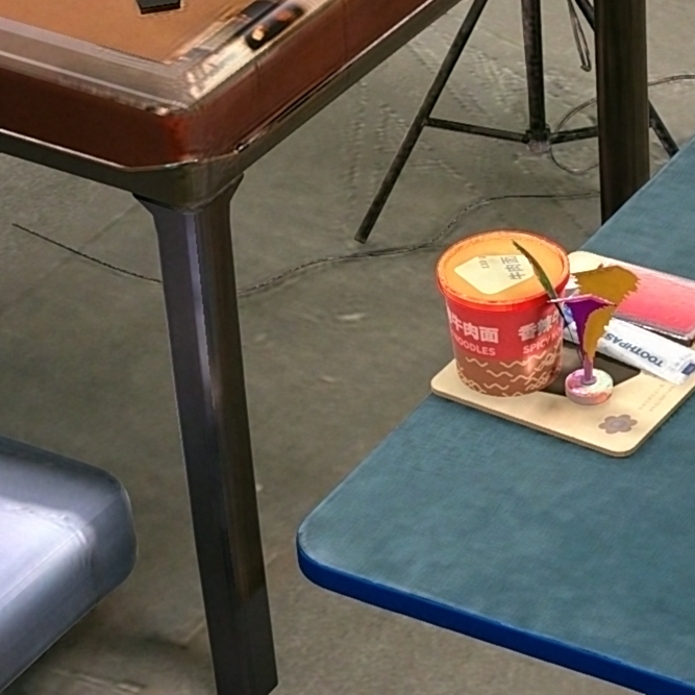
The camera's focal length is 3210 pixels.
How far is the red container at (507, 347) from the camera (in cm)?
285.3
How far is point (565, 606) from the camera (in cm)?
261.5
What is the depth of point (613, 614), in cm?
260.4
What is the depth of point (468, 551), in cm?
268.1
